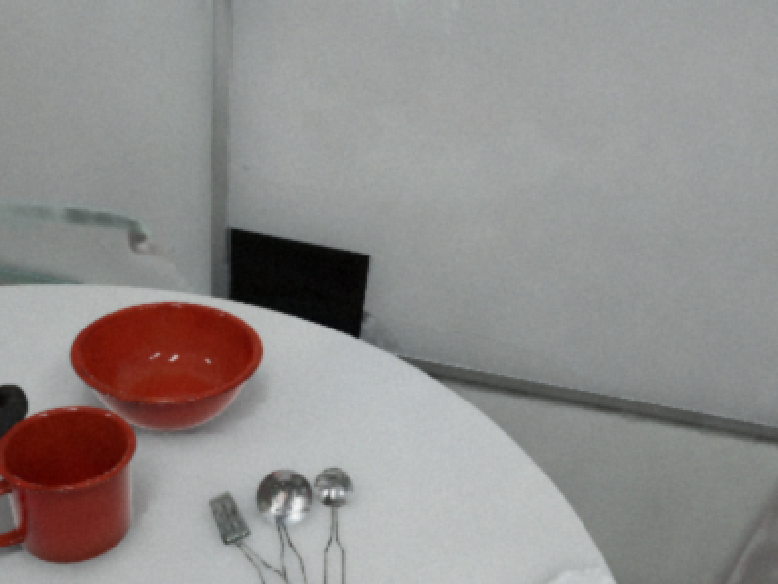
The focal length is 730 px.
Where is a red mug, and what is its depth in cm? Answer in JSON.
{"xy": [62, 454], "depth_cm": 56.9}
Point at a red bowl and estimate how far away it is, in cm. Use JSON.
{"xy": [188, 389], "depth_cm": 71.8}
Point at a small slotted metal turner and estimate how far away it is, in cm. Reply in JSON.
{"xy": [237, 531], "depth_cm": 58.2}
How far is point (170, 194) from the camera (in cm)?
104.7
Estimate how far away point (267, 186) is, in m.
1.018
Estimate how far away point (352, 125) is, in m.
0.963
